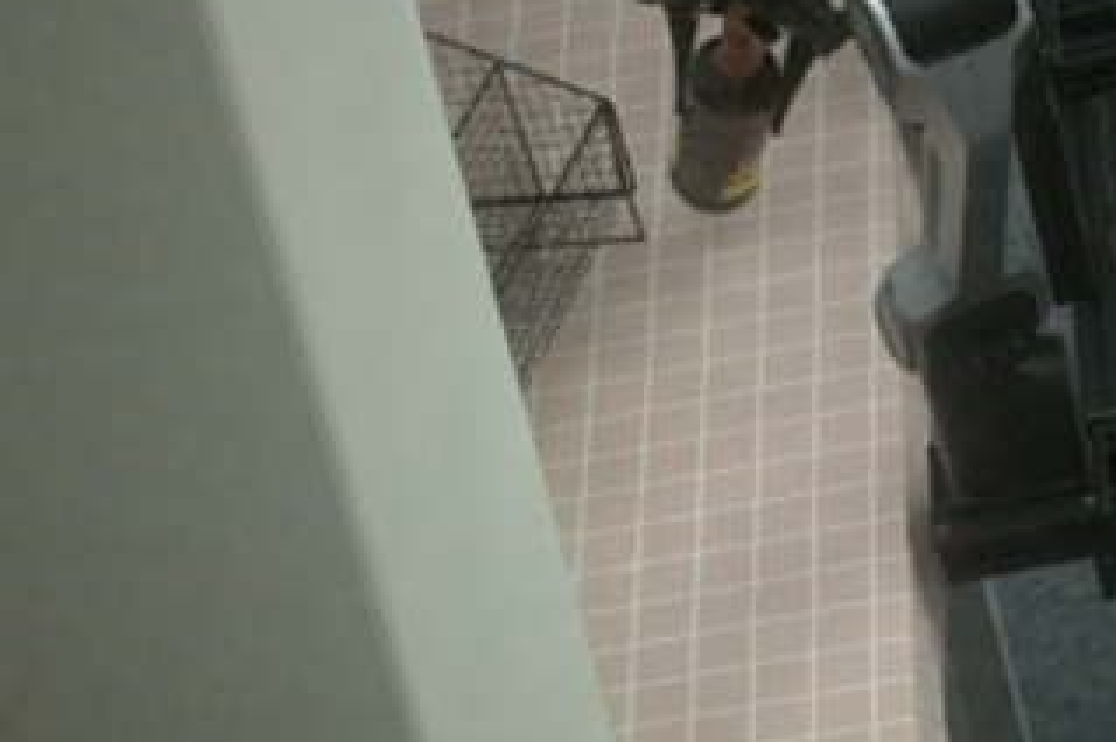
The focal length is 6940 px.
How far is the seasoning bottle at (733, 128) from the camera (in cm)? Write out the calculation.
Actual span ≈ 5.9 cm
Endpoints: (682, 118), (769, 136)
Span in the image = √((769 − 682)² + (136 − 118)²) = 89 px
Depth = focal length × actual span / span in the image = 6940 × 5.9 / 89 = 460.1 cm
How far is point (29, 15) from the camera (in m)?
3.067
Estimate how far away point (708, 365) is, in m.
4.570
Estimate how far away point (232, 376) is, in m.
3.162
